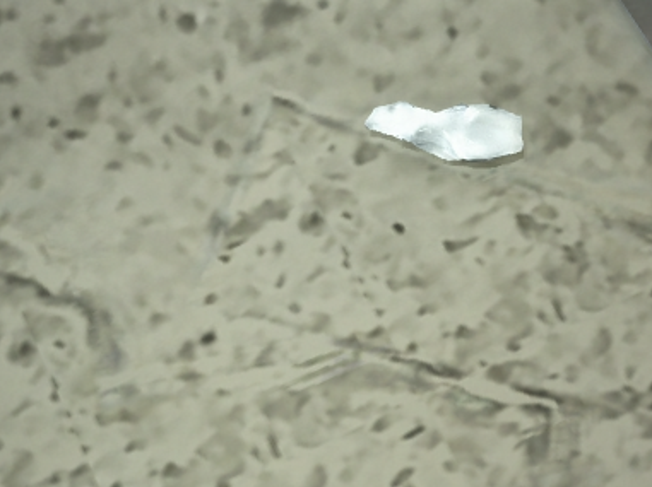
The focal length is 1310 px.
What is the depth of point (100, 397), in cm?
20.2
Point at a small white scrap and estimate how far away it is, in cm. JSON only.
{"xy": [485, 127], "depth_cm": 21.7}
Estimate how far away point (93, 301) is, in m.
0.21
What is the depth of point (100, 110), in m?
0.22
